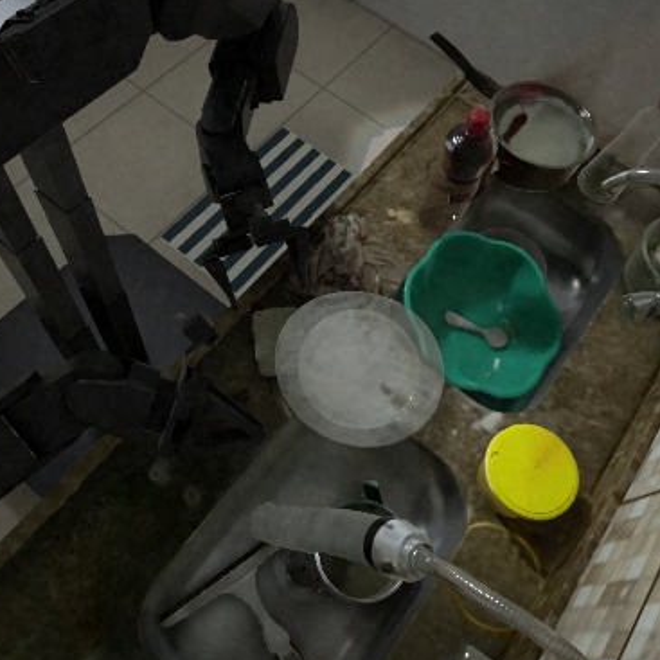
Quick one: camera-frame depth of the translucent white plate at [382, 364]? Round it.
It's about 89 cm away.
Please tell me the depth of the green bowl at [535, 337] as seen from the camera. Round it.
Close to 108 cm.
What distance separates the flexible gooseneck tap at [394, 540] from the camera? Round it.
Estimated at 53 cm.
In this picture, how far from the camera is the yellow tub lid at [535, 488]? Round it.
Estimated at 79 cm.
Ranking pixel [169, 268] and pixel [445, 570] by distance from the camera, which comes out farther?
That's pixel [169, 268].
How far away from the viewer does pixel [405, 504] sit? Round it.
About 98 cm from the camera.
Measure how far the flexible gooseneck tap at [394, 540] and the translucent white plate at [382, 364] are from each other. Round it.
The distance is about 38 cm.
